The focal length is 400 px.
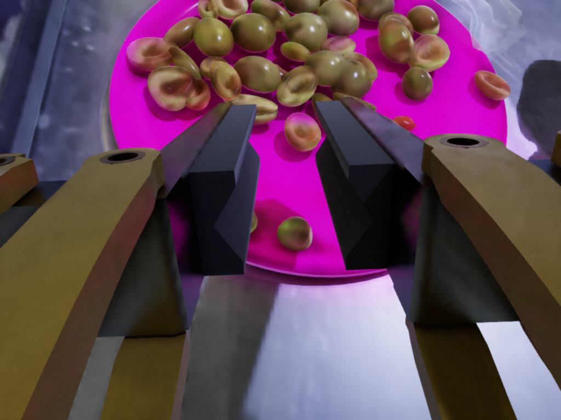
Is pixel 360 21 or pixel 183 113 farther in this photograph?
pixel 360 21

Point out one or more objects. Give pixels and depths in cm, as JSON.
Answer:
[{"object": "crumpled cling film", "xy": [496, 26], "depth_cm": 19.0}, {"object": "half olive", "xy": [307, 129], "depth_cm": 16.5}]

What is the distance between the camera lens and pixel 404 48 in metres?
0.186

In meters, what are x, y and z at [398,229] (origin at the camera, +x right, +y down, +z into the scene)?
(0.019, 0.003, 0.064)

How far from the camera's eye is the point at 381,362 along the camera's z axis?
0.131 metres

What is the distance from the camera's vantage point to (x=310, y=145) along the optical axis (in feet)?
0.524

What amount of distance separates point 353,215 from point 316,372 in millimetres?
73

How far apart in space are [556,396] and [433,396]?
0.113 meters

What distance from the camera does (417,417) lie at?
0.124 m

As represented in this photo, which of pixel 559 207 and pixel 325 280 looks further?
pixel 325 280

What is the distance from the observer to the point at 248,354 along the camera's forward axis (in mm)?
130

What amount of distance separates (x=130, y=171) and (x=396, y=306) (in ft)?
0.384

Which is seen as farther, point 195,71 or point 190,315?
point 195,71

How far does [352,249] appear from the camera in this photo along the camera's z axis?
0.071 metres

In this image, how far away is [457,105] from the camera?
0.183m

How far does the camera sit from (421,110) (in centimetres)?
18.3

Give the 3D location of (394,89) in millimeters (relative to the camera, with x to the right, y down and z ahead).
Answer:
(54, -57, 188)

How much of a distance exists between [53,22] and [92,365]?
0.152 metres
